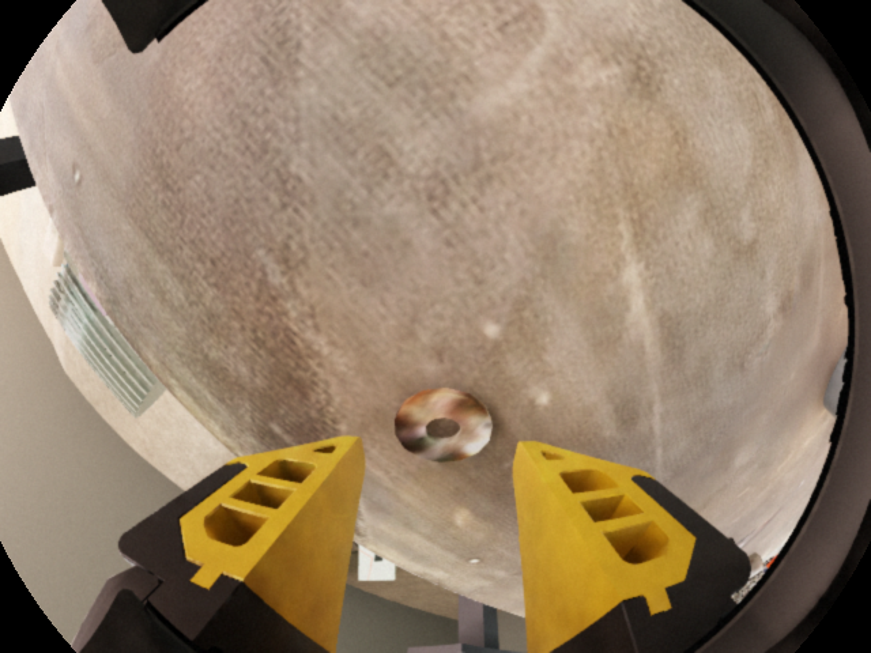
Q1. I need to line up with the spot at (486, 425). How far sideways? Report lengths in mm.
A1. About 15 millimeters to the right.

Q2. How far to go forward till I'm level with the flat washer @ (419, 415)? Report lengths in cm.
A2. That'd be 0.8 centimeters.

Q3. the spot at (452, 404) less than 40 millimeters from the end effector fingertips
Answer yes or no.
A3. yes

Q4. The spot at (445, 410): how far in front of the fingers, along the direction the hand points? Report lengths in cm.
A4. The spot at (445, 410) is 0.8 centimeters ahead.

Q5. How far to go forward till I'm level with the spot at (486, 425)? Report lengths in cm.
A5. 0.8 centimeters along the approach axis.

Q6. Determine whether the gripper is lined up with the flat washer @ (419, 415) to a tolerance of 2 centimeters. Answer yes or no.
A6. yes

